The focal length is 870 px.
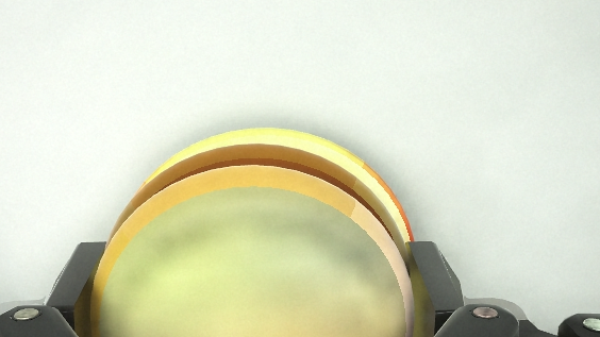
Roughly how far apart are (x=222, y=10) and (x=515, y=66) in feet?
0.236

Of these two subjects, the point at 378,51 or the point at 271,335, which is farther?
the point at 378,51

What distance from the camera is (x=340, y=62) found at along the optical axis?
0.212m

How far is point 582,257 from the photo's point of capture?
0.736 ft

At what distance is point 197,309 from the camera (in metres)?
0.168

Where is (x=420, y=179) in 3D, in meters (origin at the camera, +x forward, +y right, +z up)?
(0.219, 0.030, -0.003)

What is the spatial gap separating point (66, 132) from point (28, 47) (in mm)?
22

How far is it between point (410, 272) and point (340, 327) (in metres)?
0.028

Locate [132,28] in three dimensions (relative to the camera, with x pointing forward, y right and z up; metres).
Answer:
(0.209, -0.040, 0.034)

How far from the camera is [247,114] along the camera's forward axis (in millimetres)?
214

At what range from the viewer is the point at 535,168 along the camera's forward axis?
0.720 feet

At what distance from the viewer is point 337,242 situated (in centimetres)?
16.5

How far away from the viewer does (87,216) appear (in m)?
0.218

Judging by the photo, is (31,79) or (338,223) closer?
(338,223)

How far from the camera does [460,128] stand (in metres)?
0.217

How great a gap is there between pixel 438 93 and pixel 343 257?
0.215 feet

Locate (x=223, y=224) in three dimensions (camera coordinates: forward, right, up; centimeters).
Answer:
(16.4, -1.4, -1.1)

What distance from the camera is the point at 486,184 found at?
0.220m

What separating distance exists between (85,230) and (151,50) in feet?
0.159

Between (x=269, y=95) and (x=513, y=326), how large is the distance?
88mm

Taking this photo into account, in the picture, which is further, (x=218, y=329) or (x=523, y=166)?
(x=523, y=166)
